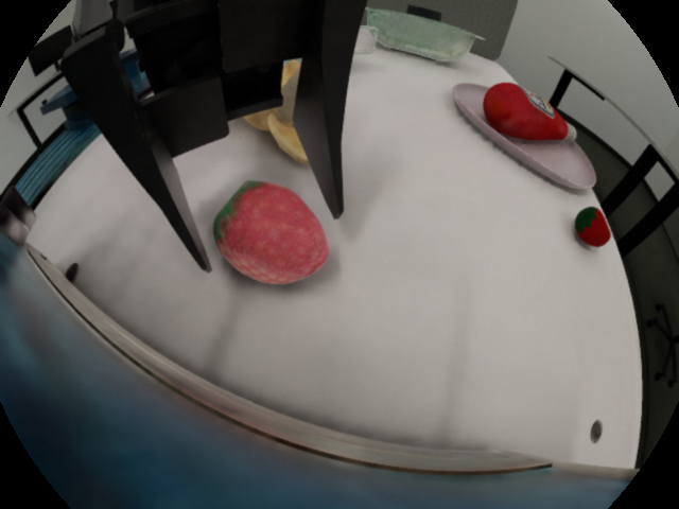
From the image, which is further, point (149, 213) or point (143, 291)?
point (149, 213)

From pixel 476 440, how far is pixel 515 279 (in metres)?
0.114

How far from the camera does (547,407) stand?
0.345ft

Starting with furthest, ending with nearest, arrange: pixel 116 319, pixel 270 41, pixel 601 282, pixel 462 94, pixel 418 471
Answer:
pixel 462 94
pixel 601 282
pixel 116 319
pixel 270 41
pixel 418 471

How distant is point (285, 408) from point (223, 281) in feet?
0.265

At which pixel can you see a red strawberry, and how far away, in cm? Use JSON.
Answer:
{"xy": [597, 230], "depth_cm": 15.5}

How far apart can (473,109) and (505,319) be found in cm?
30.9

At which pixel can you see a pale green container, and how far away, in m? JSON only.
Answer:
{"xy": [441, 48], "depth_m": 0.388}

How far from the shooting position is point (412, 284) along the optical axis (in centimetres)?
14.8

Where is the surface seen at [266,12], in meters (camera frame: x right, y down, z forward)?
(-0.031, -0.102, 0.069)

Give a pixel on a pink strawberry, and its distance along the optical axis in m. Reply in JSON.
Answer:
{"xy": [283, 223], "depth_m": 0.112}

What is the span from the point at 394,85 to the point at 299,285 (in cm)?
33.6

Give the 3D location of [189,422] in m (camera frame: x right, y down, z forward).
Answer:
(-0.034, 0.038, 0.041)

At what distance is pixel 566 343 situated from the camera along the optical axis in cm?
12.9

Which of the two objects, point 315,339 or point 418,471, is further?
point 315,339

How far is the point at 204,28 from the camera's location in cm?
7.4

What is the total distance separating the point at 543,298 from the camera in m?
0.147

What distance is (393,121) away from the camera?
24.9cm

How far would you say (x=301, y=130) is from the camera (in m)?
0.141

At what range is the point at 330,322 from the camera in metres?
0.133
